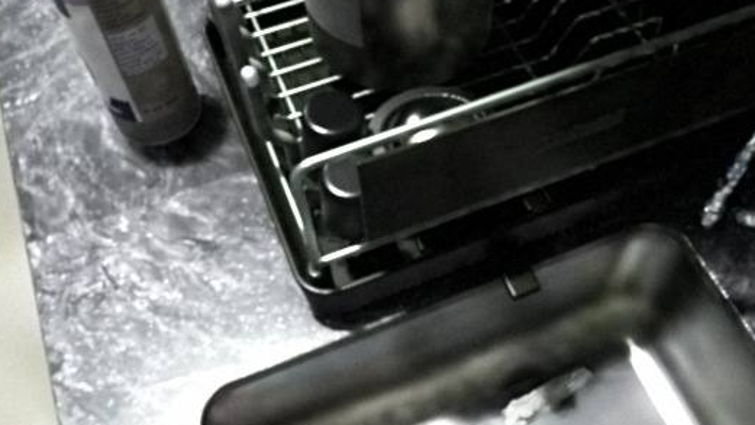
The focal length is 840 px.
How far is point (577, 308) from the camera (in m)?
0.750
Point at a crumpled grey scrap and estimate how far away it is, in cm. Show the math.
Pixel: (522, 412)
Edge pixels: (505, 421), (592, 373)
Span in the image = sqrt((592 - 505)^2 + (421 - 373)^2) = 99 px
Real span: about 9.0 cm
Depth = focal length * real span / span in the image = 840 * 9.0 / 99 = 76.4 cm
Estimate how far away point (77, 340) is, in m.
0.616
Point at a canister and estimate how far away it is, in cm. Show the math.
Pixel: (158, 80)
Edge pixels: (87, 67), (176, 35)
Span in the image = sqrt((176 - 87)^2 + (67 - 35)^2) = 95 px
Real span: about 7.1 cm
Depth = focal length * real span / span in the image = 840 * 7.1 / 95 = 62.8 cm
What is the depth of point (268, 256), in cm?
65.2
